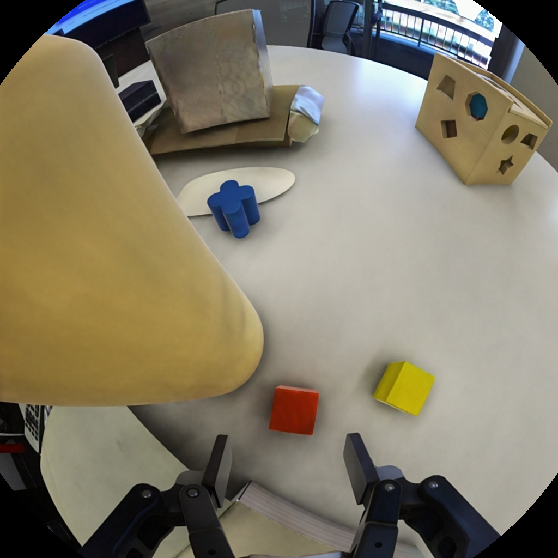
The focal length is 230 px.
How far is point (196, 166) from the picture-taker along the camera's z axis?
0.277 m

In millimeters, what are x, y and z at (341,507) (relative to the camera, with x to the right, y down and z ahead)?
(51, 185, 120)

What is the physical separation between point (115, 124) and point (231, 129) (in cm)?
25.5

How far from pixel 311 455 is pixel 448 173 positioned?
36.2 centimetres

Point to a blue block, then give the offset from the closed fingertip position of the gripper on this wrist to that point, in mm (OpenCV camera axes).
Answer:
(228, 202), offset (-48, -158, 81)

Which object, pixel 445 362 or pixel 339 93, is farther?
pixel 339 93

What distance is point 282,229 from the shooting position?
22.2cm

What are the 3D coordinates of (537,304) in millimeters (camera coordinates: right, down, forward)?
(312, 31, 157)

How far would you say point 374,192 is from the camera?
0.759ft

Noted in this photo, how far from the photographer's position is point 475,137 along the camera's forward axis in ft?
0.569

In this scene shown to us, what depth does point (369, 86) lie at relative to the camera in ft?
1.159

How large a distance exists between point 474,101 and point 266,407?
1.601 feet

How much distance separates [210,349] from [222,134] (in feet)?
0.844

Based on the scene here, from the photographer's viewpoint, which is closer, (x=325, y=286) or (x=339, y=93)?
(x=325, y=286)

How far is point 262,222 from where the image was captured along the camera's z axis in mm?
228

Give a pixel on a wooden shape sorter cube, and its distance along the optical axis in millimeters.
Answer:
(447, 78), 169 millimeters

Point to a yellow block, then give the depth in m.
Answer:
(412,381), 0.130 m

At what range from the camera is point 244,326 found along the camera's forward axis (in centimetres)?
12.3

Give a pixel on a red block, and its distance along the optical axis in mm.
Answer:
(303, 405), 135 mm

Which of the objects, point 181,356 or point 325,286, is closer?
point 181,356

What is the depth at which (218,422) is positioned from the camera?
0.524ft
